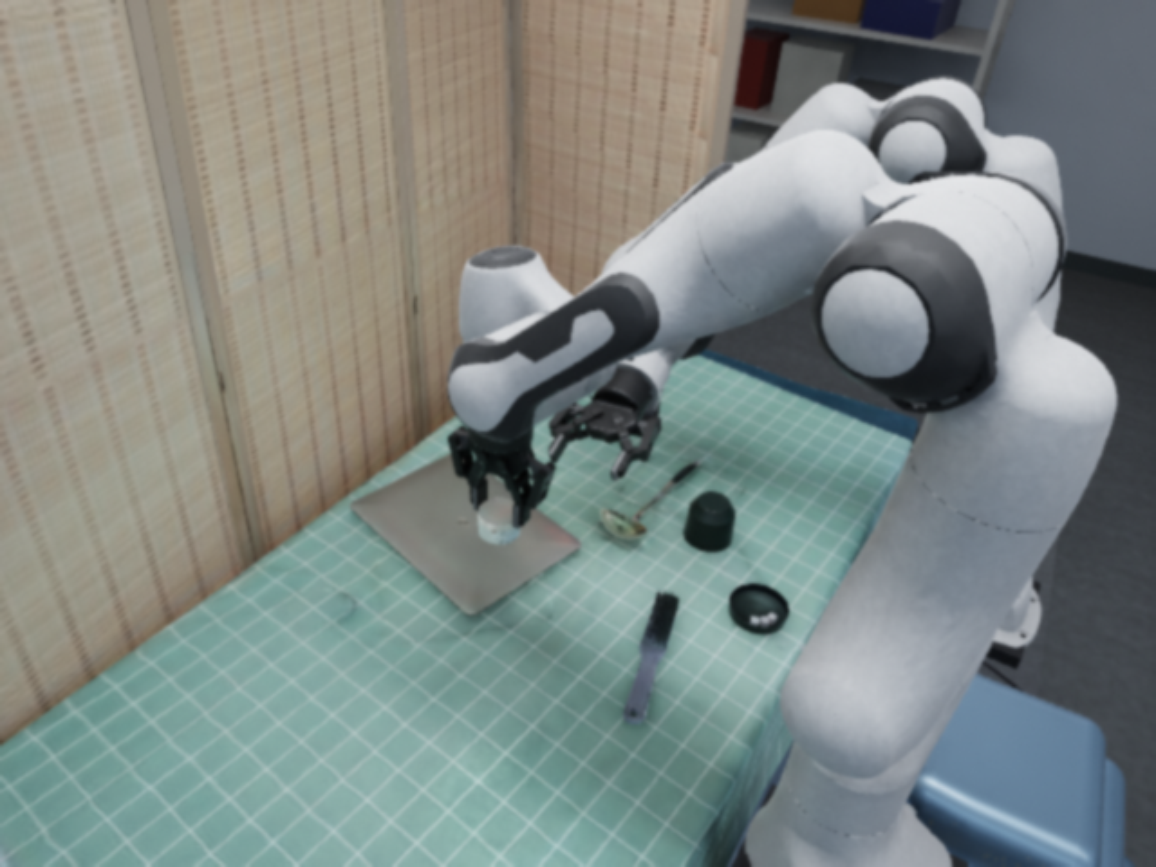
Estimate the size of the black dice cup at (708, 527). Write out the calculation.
Real size ≈ 8.9 cm
Opposite edges: (703, 550), (718, 493)
Size in the image = sqrt((718 - 703)^2 + (550 - 493)^2) = 59 px
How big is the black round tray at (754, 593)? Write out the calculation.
Real size ≈ 8.6 cm
Opposite edges: (728, 608), (789, 608)
Size in the image = 789 - 728 = 61 px
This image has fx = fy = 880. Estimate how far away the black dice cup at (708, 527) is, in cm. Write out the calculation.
Depth = focal length * real size / size in the image = 880 * 8.9 / 59 = 132.7 cm
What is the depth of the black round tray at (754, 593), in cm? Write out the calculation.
Depth = focal length * real size / size in the image = 880 * 8.6 / 61 = 124.1 cm
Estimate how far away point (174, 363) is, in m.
1.132
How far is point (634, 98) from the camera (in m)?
1.690
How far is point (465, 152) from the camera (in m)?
1.685
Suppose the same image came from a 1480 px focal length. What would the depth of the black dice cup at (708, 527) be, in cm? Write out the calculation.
Depth = focal length * real size / size in the image = 1480 * 8.9 / 59 = 223.3 cm
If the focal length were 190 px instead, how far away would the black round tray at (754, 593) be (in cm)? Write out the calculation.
Depth = focal length * real size / size in the image = 190 * 8.6 / 61 = 26.8 cm
